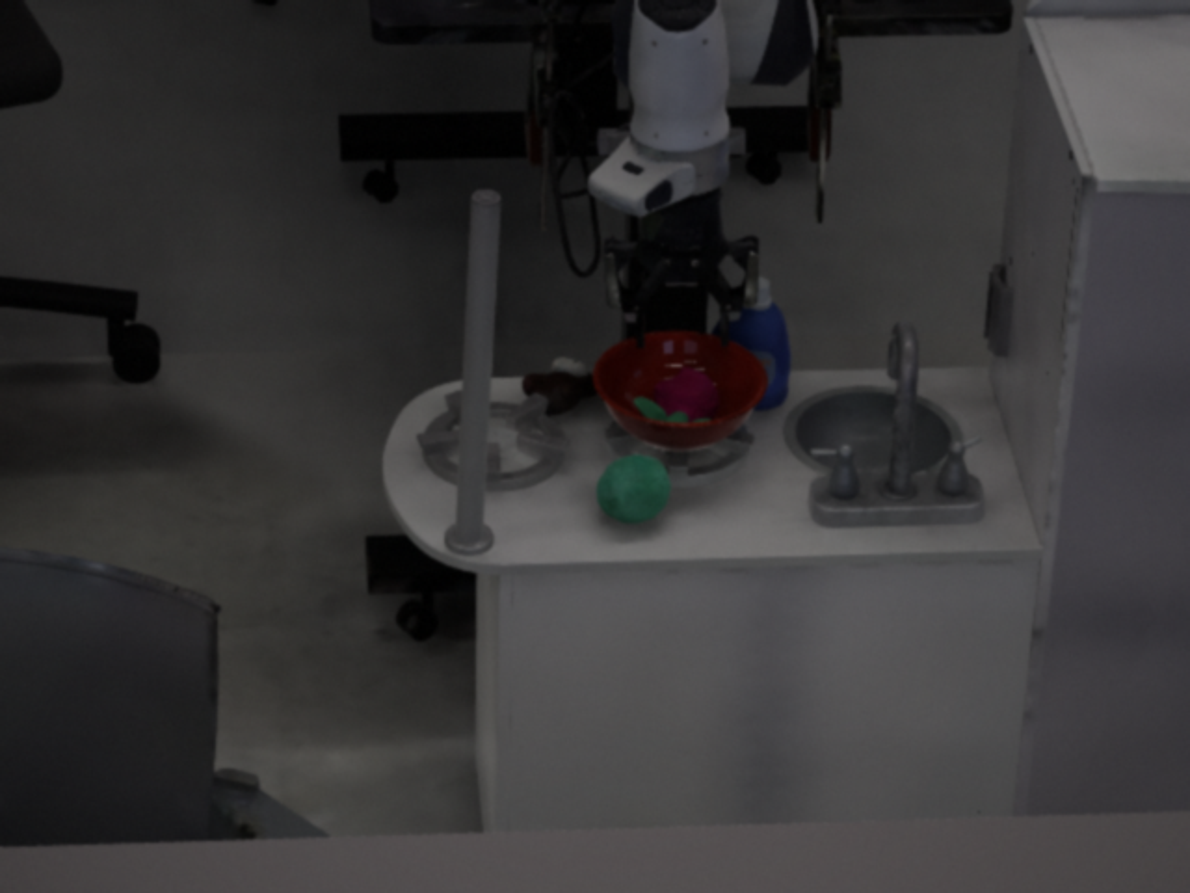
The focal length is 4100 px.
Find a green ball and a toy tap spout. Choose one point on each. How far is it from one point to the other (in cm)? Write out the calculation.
Green ball: at (640, 486), depth: about 363.2 cm
Toy tap spout: at (899, 343), depth: about 363.6 cm
Gap in the image plane: about 26.2 cm
Depth gap = 363.6 - 363.2 = 0.4 cm
Straight-line distance = sqrt(gap in the image plane^2 + depth gap^2) = sqrt(26.2^2 + 0.4^2) = 26.2 cm
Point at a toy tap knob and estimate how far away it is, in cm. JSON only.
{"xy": [845, 466], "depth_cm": 366.4}
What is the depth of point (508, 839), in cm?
231.7
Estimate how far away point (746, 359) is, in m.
3.76
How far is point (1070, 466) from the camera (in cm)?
360.8
